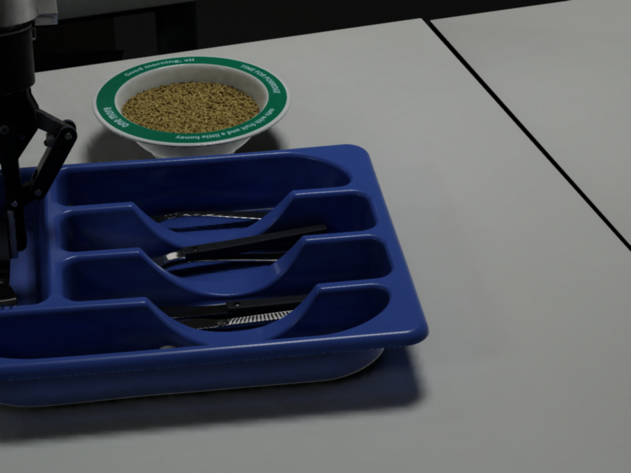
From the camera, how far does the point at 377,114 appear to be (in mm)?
1694

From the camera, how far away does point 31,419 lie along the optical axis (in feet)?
4.29

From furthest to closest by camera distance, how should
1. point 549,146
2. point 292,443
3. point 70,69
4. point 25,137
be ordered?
1. point 70,69
2. point 549,146
3. point 25,137
4. point 292,443

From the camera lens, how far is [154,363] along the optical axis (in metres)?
1.29

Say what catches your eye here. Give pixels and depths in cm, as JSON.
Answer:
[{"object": "white bowl", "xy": [213, 68], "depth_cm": 167.1}, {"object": "black-handled spoon", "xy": [248, 242], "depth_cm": 146.6}, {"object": "rice", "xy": [189, 87], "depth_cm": 166.4}]

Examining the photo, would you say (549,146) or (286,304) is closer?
(286,304)

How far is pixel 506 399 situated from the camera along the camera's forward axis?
4.352 ft

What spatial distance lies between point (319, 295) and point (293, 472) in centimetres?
15.5

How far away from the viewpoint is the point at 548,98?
1.72m

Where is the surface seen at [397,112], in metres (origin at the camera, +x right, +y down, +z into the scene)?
(0.073, -0.110, 1.697)

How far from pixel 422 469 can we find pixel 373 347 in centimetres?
9.7

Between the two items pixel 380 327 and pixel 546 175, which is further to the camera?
pixel 546 175

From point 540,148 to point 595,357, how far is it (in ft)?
1.05

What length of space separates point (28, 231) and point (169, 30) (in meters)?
0.50

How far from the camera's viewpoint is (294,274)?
142.7 centimetres

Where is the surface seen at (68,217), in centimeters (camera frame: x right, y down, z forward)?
(-18.7, -1.4, 145.5)

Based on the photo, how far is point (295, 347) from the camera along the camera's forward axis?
4.268 ft

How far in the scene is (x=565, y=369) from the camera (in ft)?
4.45
